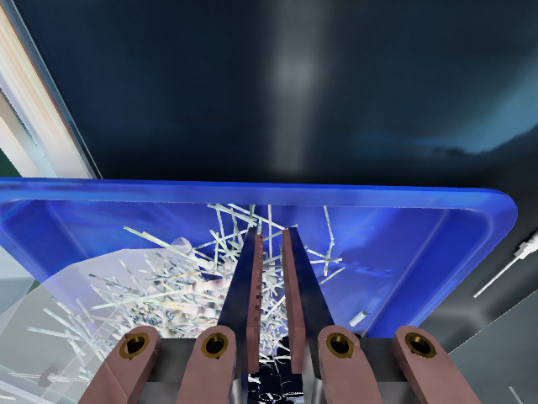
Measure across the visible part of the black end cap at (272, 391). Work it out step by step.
Physical span ≈ 2.5 cm
Edge pixels: (258, 391), (281, 391)
Apparent span = 281 - 258 = 23 px
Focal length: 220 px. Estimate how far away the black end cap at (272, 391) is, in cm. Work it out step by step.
Depth = focal length × physical span / apparent span = 220 × 2.5 / 23 = 23.9 cm
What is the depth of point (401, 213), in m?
0.128
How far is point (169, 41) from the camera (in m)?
0.086
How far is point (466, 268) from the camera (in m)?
0.128
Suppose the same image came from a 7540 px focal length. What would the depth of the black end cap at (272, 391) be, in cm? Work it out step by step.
Depth = focal length × physical span / apparent span = 7540 × 2.5 / 23 = 819.6 cm
